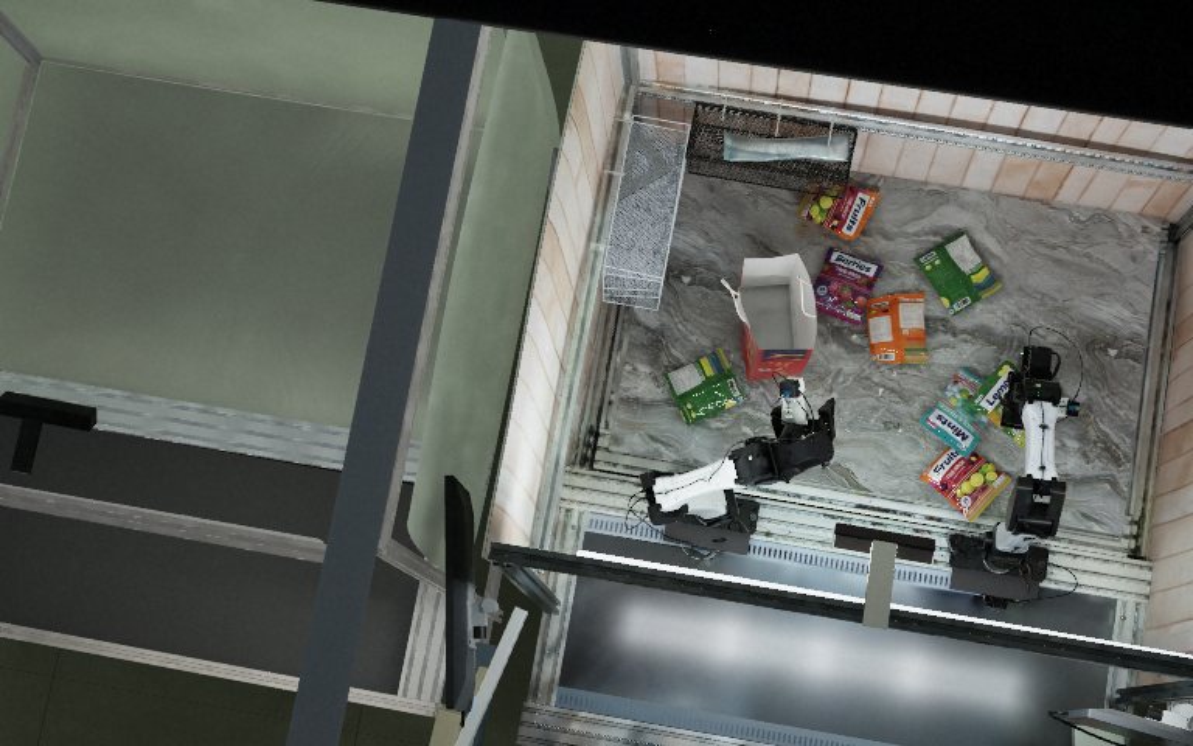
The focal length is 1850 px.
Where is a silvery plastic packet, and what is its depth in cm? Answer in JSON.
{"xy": [839, 149], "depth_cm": 370.1}
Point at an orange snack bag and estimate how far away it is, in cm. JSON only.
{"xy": [893, 327], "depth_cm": 396.1}
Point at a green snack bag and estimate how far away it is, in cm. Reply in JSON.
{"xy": [954, 272], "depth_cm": 397.7}
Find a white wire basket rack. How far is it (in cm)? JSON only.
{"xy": [657, 199], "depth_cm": 368.4}
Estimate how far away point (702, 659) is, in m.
3.879
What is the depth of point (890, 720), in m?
3.832
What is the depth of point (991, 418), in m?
3.826
